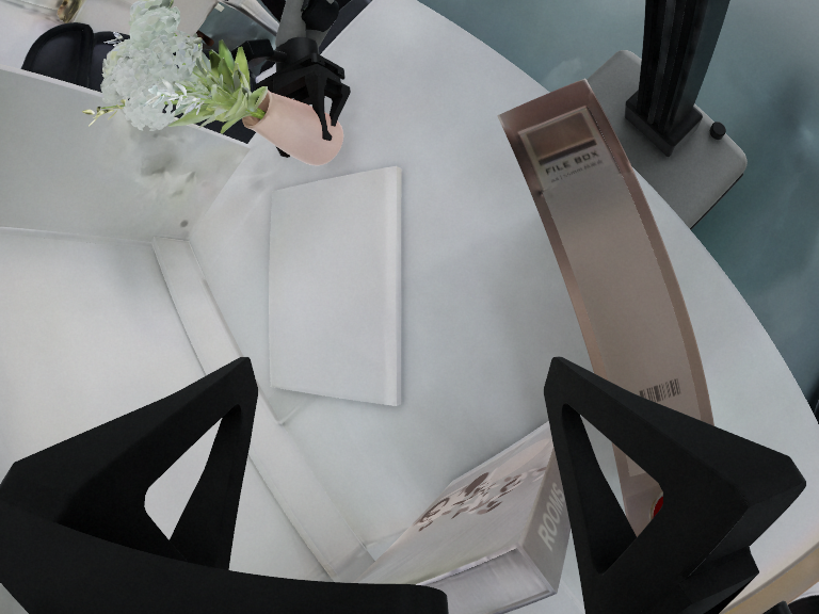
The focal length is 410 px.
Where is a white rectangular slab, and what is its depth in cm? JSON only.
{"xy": [340, 308], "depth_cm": 52.2}
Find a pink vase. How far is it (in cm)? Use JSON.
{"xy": [303, 136], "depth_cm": 41.0}
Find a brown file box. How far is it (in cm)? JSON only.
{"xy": [615, 265], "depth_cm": 18.3}
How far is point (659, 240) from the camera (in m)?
0.173
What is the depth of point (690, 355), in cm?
16.6
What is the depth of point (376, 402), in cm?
49.8
